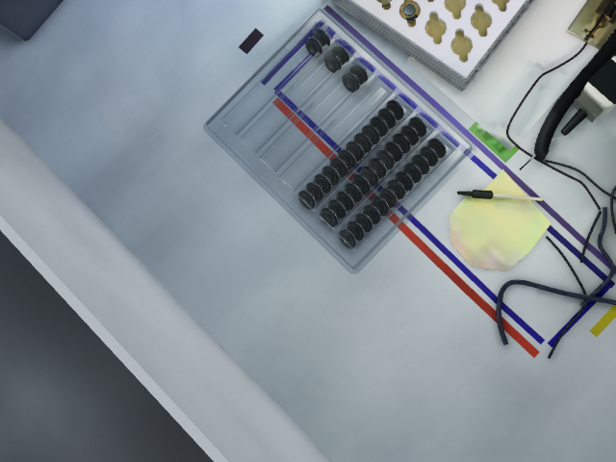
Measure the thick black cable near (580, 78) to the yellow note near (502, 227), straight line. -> 24.7cm
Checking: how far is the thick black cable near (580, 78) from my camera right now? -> 125.3cm
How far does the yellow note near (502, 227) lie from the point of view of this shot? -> 124.9cm
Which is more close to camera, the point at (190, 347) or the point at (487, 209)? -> The point at (190, 347)
